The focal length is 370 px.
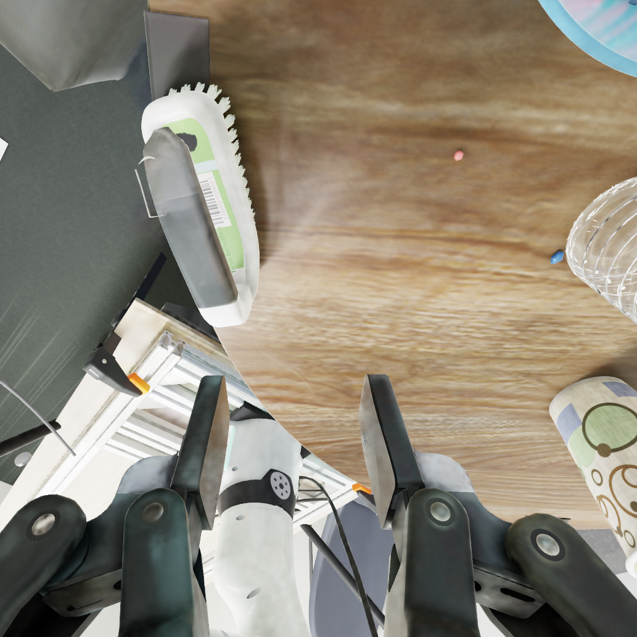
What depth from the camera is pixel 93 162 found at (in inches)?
44.35

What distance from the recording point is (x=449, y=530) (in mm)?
73

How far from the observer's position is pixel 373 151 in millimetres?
196

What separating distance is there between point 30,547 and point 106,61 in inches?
41.76

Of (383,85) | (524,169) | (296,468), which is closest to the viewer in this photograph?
(383,85)

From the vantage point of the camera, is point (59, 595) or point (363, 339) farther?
point (363, 339)

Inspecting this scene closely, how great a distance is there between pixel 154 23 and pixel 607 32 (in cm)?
16.8

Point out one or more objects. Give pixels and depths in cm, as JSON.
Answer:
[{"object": "blue bowl", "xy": [608, 20], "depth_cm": 13.7}, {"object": "brush", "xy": [182, 156], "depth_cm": 13.3}]

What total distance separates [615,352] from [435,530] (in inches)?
11.22

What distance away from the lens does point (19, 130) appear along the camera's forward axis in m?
1.064

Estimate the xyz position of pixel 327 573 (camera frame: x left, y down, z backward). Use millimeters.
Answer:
(-31, 1066, -1524)

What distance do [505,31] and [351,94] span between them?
2.67 inches

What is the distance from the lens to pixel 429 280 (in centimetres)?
24.2

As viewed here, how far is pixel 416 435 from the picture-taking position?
0.332m

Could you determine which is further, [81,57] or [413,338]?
[81,57]

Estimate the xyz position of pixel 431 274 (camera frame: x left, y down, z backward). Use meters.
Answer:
(-0.069, -0.026, -0.240)

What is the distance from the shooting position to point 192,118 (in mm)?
155

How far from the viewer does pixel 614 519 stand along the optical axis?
242 mm
